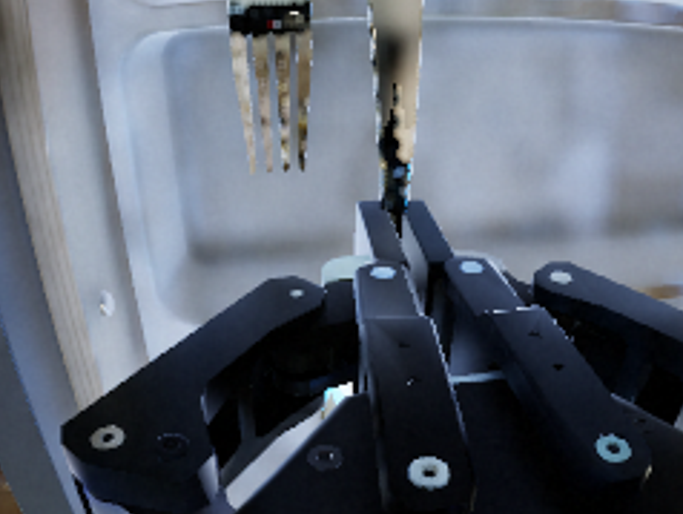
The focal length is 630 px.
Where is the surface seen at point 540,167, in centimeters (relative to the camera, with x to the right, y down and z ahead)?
(8.9, -3.9, 27.0)

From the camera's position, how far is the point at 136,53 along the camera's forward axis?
191 millimetres

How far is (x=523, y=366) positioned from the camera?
0.304 feet

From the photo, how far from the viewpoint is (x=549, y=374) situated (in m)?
0.09

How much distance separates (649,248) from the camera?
0.27m

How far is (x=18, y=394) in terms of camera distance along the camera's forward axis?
0.15 metres

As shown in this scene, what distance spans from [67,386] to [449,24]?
193 mm

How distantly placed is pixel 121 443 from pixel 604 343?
9.6cm

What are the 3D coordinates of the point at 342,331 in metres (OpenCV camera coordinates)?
(0.000, 0.014, 0.121)

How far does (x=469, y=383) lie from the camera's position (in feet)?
0.33

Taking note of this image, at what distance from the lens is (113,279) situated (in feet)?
0.69

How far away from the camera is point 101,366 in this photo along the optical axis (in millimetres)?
189

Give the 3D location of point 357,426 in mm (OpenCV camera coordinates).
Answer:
(3, 25, 91)

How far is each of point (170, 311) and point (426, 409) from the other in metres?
0.16

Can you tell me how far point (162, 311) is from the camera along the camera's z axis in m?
0.23

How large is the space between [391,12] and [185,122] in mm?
123
